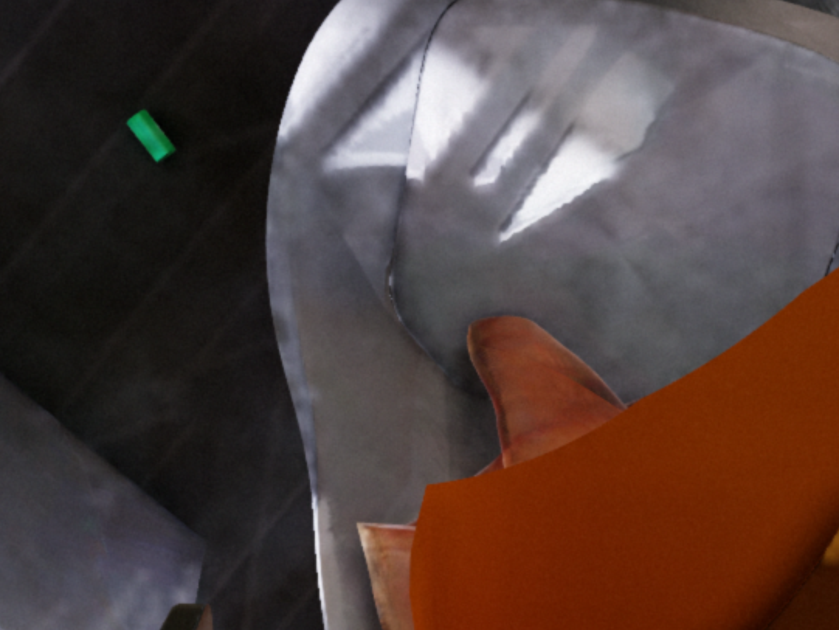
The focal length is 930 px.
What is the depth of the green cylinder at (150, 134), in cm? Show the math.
Physical span ≈ 6.2 cm
Endpoints: (134, 115), (167, 156)
Apparent span = √((167 − 134)² + (156 − 115)²) = 53 px
Distance from the camera = focal length × physical span / apparent span = 930 × 6.2 / 53 = 108.8 cm
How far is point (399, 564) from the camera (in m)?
0.668
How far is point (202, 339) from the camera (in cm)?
122.1
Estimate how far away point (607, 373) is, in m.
0.965
